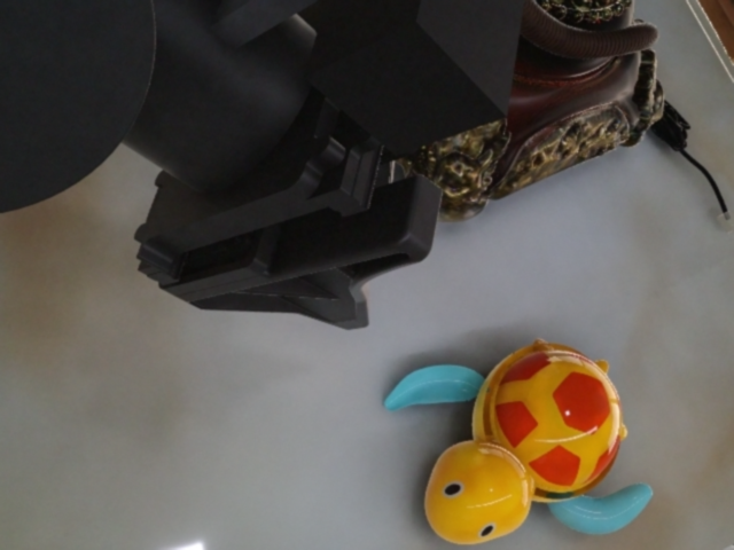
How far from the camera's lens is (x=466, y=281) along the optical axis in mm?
391

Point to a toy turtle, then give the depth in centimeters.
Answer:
(521, 453), 31.7 centimeters

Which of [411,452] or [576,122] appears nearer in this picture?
[411,452]

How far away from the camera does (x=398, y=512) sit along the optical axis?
328mm

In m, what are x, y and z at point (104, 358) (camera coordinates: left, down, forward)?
(0.109, 0.035, 0.311)

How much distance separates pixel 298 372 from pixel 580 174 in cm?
22.4

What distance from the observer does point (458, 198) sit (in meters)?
0.372

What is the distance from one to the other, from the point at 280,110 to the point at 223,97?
1.5cm

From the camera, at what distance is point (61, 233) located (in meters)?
0.327

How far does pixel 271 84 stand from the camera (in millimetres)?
186

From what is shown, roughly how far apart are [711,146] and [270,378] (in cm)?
35.3

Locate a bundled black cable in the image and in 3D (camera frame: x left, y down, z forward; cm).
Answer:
(673, 128), at (-19.6, -9.3, 47.8)

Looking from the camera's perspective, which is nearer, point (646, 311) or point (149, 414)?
point (149, 414)

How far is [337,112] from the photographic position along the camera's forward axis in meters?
0.189

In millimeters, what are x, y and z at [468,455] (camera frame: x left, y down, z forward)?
(-42, 75, 312)

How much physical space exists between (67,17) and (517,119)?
0.294 metres

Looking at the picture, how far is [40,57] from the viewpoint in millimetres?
102

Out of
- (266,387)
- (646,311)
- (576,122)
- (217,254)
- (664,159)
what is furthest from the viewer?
(664,159)

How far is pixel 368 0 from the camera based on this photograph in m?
0.125
